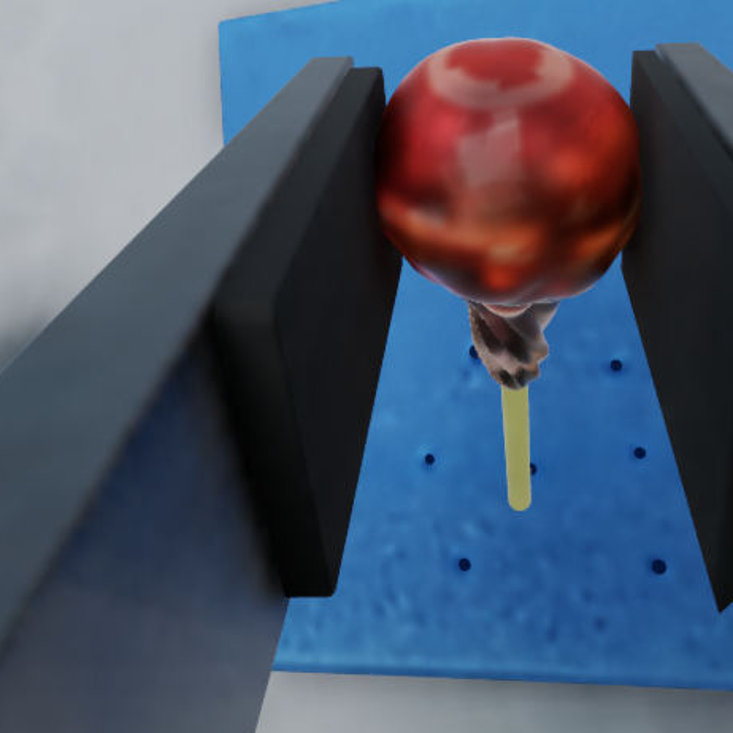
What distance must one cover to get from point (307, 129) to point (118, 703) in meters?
0.038

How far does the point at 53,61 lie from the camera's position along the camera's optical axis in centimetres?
27.2

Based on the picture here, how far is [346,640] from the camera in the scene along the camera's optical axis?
23.8cm

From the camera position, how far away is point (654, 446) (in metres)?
0.199

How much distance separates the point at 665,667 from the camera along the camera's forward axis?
205mm

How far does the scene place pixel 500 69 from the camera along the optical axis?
0.057m

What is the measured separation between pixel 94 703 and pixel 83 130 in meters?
0.275

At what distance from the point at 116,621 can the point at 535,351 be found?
63 mm

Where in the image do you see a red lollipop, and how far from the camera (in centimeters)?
(540, 214), 5.7 centimeters

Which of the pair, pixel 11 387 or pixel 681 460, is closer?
pixel 11 387

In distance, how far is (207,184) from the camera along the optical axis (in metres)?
0.048

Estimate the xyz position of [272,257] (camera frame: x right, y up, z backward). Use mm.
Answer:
(-5, 6, -41)

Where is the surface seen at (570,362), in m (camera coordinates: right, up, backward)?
(0.058, 0.003, -0.204)

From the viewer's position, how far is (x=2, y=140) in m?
0.283

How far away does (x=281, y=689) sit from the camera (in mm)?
264

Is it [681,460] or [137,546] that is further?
[681,460]

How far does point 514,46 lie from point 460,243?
1.8 centimetres
